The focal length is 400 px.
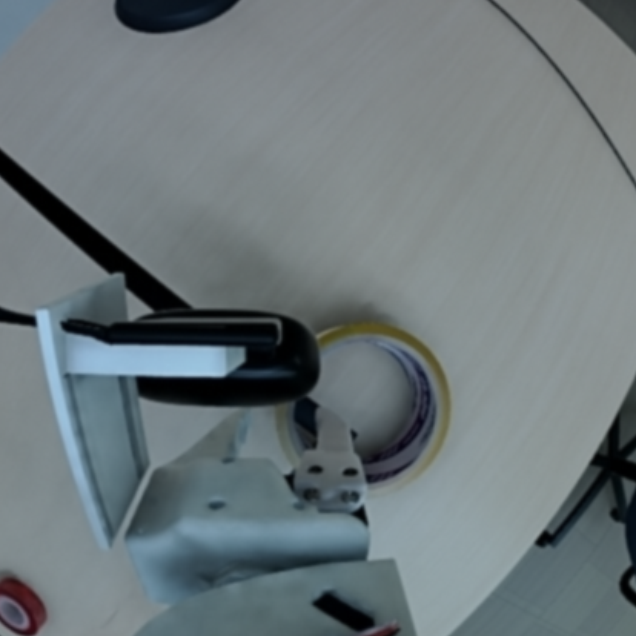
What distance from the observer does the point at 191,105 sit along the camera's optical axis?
24.3cm

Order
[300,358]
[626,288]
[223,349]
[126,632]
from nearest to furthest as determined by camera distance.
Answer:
[223,349]
[300,358]
[126,632]
[626,288]

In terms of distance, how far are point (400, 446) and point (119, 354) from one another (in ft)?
0.651

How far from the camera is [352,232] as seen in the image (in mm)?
248

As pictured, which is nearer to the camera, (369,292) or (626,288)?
(369,292)

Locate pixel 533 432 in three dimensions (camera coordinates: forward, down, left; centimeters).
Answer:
(25.5, 8.2, -16.0)

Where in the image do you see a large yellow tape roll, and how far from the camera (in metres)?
(435,412), 0.204 metres

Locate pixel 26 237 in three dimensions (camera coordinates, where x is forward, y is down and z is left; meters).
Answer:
(0.228, -0.061, 0.208)

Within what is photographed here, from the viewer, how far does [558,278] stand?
262 mm

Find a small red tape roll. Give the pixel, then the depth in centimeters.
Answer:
(26, 627), 19.1 centimeters

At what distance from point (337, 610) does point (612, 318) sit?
31.5 cm

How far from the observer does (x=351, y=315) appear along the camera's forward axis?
24.6cm

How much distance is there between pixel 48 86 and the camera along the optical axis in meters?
0.233

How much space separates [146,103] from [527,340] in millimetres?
322

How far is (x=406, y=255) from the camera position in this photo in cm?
25.1

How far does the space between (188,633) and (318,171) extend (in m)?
0.250

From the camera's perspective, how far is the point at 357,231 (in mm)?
249

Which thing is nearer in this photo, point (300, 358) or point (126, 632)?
point (300, 358)

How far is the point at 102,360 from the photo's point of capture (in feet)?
0.221
